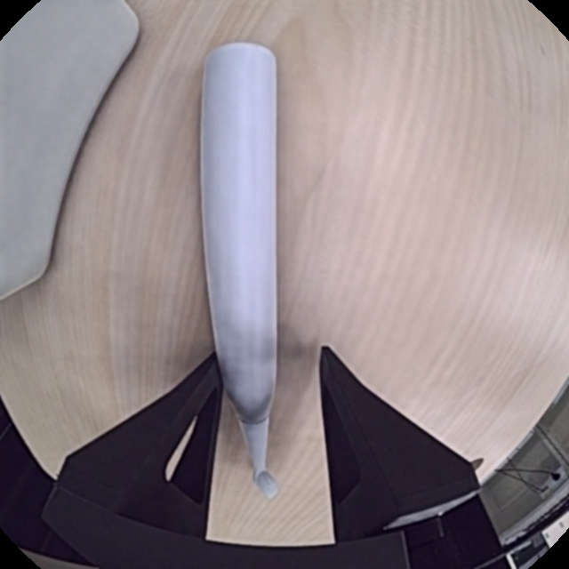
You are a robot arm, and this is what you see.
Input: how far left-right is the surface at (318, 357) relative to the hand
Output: 22 mm to the right
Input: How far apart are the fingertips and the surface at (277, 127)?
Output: 94 mm
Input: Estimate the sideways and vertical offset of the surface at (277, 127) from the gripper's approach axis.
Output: 3 mm to the right; 90 mm up
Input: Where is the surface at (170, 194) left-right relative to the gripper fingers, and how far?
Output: 40 mm to the left
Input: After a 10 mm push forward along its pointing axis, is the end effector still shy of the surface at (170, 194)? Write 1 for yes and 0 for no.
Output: 1
